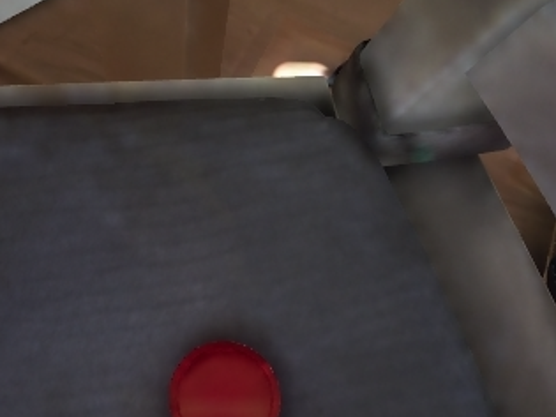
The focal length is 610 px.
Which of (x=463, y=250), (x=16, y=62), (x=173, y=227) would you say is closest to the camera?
(x=173, y=227)

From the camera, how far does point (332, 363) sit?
19.5 centimetres

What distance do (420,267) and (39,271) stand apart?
0.12m

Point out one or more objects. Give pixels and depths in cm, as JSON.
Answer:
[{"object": "red disc", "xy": [228, 409], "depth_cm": 18.2}]

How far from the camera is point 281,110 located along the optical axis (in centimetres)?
21.5

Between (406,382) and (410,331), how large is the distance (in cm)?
1.5

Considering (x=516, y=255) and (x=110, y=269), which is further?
(x=516, y=255)

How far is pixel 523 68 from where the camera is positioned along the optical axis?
17.2cm

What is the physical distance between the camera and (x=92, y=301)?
0.609ft

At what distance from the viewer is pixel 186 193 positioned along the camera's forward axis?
0.654ft

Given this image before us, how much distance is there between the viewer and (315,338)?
0.20 meters

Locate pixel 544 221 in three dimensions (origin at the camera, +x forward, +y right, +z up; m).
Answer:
(0.753, 0.291, -0.016)

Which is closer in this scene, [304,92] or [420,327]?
[420,327]

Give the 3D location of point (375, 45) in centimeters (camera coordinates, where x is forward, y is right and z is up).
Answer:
(22.0, 3.2, 5.6)

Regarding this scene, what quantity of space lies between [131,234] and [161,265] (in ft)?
0.05

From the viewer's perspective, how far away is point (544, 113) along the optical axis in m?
0.17

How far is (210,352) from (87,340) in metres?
0.04

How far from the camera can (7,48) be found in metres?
0.72
